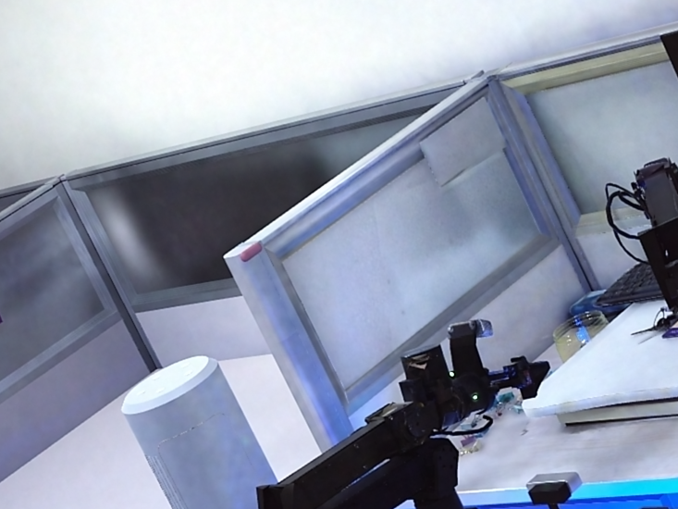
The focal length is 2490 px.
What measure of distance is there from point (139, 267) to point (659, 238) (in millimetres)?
1990

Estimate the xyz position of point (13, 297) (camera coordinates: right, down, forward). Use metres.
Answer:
(-0.643, 0.085, 4.925)

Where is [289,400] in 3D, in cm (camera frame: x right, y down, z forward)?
(-9.0, 26.2, 447.8)

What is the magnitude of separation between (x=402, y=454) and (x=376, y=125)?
105.0cm

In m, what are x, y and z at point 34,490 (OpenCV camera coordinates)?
(-0.571, 0.442, 4.681)

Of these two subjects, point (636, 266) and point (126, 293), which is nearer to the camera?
point (636, 266)

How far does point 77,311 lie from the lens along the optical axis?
16.463 ft

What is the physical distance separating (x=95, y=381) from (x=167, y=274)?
269 mm

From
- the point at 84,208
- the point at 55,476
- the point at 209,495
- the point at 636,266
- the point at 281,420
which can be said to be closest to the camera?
the point at 209,495

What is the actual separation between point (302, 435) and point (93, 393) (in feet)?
2.860

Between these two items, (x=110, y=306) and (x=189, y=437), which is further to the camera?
(x=110, y=306)

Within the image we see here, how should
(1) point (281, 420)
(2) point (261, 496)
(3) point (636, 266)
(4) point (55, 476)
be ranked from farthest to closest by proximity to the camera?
(4) point (55, 476)
(1) point (281, 420)
(3) point (636, 266)
(2) point (261, 496)

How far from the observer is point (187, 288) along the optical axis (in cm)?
492.1

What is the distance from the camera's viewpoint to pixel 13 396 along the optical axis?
4.882 metres

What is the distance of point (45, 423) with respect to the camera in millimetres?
4923

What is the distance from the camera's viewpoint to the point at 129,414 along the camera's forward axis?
3.492 metres

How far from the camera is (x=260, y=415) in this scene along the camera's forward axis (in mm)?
4472

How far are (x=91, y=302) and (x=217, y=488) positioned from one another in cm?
160.3

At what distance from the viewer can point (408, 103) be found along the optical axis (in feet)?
13.827

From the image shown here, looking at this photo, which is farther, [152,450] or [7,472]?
[7,472]

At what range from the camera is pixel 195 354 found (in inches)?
196.65

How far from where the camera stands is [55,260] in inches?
196.75

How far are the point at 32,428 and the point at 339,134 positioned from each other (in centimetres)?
96.2
